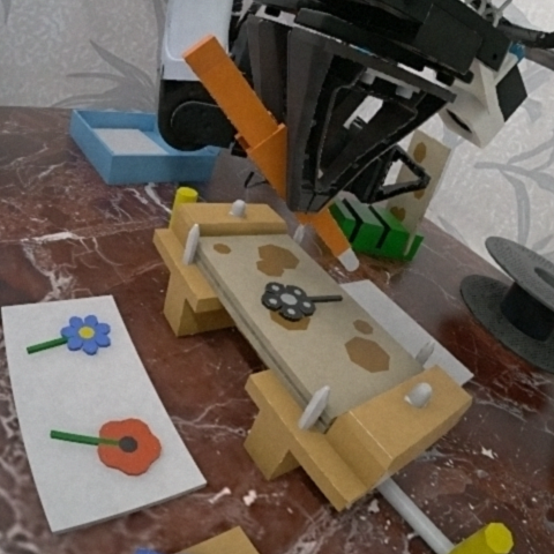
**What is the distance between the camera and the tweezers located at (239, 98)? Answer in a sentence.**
From where the picture was taken, the tweezers located at (239, 98) are about 13.3 centimetres away.

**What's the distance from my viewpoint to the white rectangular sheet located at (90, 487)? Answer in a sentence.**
Relative to the camera, the white rectangular sheet located at (90, 487) sits at a depth of 14.5 centimetres.

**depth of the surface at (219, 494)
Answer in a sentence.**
The z-distance from the camera to the surface at (219, 494) is 17.0 centimetres.

